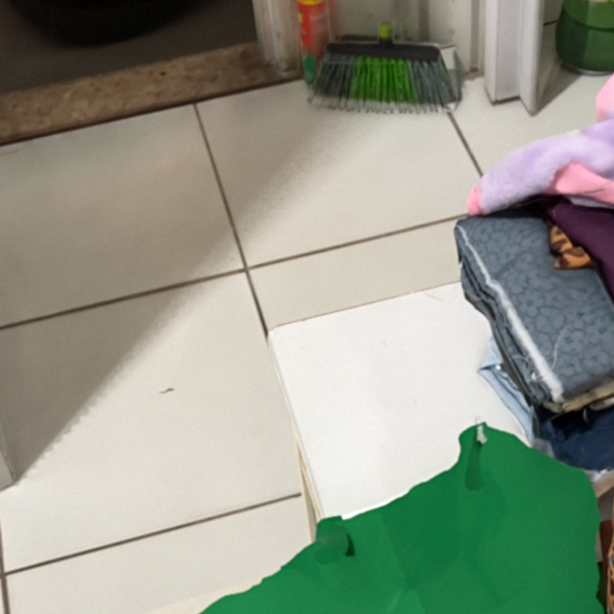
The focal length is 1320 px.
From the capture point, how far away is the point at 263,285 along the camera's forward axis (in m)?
2.239

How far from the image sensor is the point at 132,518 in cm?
197.4

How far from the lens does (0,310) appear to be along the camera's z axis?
7.381 ft

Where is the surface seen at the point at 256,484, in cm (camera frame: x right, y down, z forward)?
(-7.3, 26.2, 199.4)

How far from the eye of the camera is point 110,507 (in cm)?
198.9

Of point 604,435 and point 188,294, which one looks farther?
point 188,294

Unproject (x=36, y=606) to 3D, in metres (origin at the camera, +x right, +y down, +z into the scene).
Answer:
(-0.376, 0.416, 1.898)

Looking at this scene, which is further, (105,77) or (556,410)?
(105,77)

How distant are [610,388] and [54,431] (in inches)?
51.55

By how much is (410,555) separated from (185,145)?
1607 millimetres

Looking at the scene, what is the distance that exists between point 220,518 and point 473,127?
0.916m

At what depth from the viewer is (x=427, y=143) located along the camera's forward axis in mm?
2428

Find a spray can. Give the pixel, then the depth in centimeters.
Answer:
(305, 2), 239.1 centimeters

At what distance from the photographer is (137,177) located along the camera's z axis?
242.8cm

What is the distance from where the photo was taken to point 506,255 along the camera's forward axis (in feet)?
3.261

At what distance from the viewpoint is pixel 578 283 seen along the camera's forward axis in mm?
957

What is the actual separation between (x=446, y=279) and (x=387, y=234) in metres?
0.144
